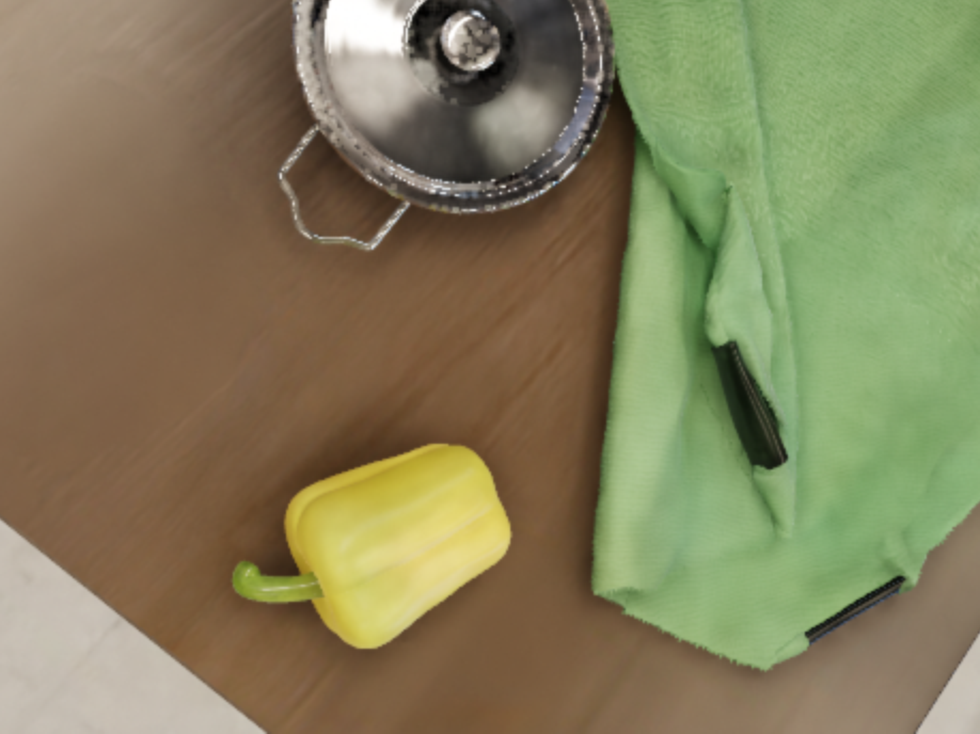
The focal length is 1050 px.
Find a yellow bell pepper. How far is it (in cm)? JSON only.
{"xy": [389, 575], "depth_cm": 28.5}
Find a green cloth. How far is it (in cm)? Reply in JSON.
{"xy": [752, 434], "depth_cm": 35.8}
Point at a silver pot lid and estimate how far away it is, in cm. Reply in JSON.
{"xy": [455, 90], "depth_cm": 30.8}
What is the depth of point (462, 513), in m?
0.297
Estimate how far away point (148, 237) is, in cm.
30.5
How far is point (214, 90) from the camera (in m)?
0.314
